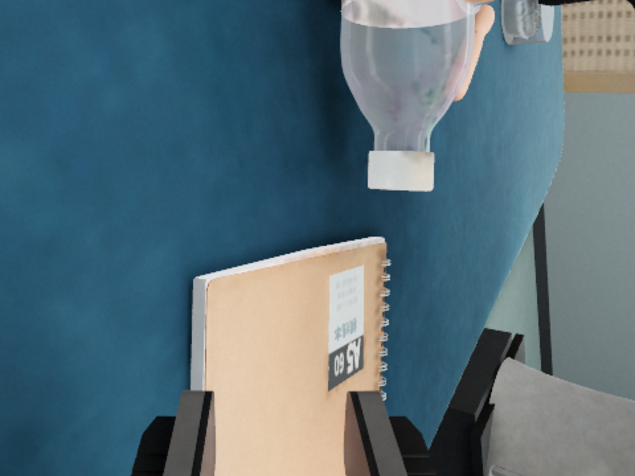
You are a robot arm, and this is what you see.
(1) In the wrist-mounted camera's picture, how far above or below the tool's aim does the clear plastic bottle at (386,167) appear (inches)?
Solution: 0.5 inches up
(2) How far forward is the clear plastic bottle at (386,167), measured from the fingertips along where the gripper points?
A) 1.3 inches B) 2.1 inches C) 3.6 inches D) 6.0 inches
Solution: D) 6.0 inches
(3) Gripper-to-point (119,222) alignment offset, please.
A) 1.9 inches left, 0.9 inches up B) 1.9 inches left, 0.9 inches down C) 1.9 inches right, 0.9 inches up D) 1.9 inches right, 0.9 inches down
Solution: A) 1.9 inches left, 0.9 inches up
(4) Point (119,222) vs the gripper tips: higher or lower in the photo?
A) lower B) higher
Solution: B) higher
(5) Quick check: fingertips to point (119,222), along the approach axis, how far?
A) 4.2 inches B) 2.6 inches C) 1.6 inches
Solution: B) 2.6 inches
